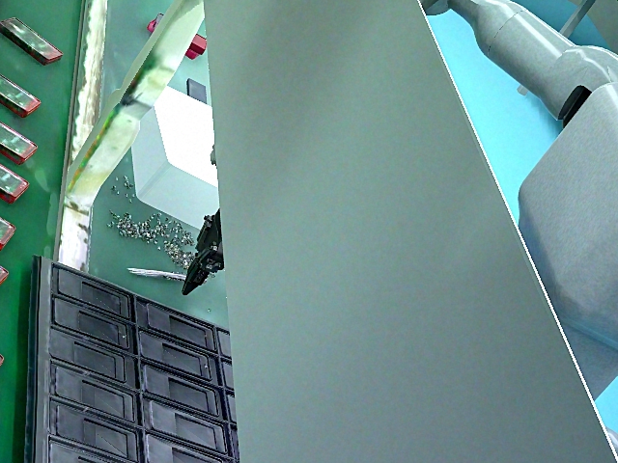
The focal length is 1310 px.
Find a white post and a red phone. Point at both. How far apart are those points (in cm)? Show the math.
White post: pixel (168, 39), depth ≈ 184.0 cm
Red phone: pixel (39, 42), depth ≈ 238.7 cm
Gap across the image ≈ 27.9 cm
Depth gap = 238.7 - 184.0 = 54.7 cm
Total distance = √(gap across the image² + depth gap²) = √(27.9² + 54.7²) = 61.4 cm
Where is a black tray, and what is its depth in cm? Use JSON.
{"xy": [42, 434], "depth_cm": 153.6}
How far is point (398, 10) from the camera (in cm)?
111.1
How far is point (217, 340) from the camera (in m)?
1.90
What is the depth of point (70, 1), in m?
2.65
